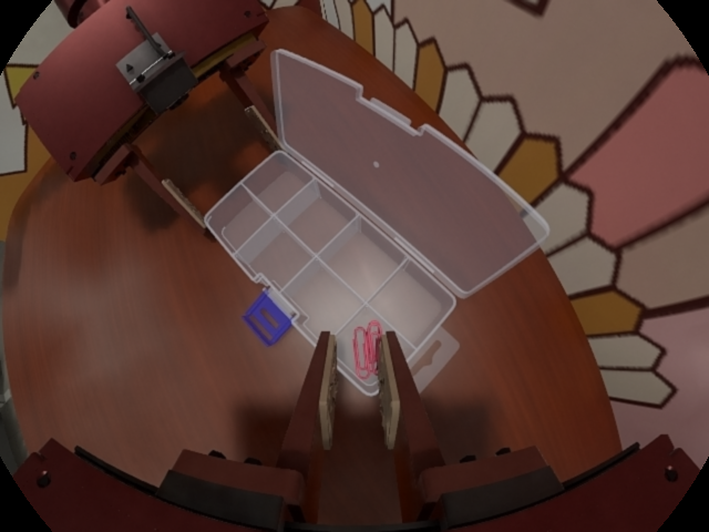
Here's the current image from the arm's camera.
Left of the end effector or right of it, where's the clear plastic sorting box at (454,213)? Use a full sentence. Answer: For alignment with the clear plastic sorting box, the direction of travel is right.
Left of the end effector or right of it, where's the point at (151,335)? Use a full sentence. Answer: For alignment with the point at (151,335), the direction of travel is left.
Left of the end effector or right of it, where's the point at (151,415)? Use a full sentence. Answer: For alignment with the point at (151,415), the direction of travel is left.
Left of the end effector or right of it, where's the point at (177,365)? Use a full sentence. Answer: For alignment with the point at (177,365), the direction of travel is left.
Camera distance of the clear plastic sorting box (inches)? Use a full sentence. Answer: The distance from the camera to the clear plastic sorting box is 3.9 inches.
How far vertically does the clear plastic sorting box sit from the gripper's forward line, in the gripper's own frame (inches)? Use a full sentence. Answer: The up/down offset of the clear plastic sorting box from the tool axis, in the gripper frame, is 2.2 inches up.
What's the approach-axis offset to the point at (177,365) from the fingertips (inches)? Use a full sentence. Answer: The along-axis distance from the fingertips to the point at (177,365) works out to 1.1 inches.
In the wrist cam view, is the point at (177,365) up or down from where the gripper points, and by how much (inches)? Use a full sentence. Answer: In the end effector frame, the vertical misalignment between the approach axis and the point at (177,365) is 1.4 inches down.
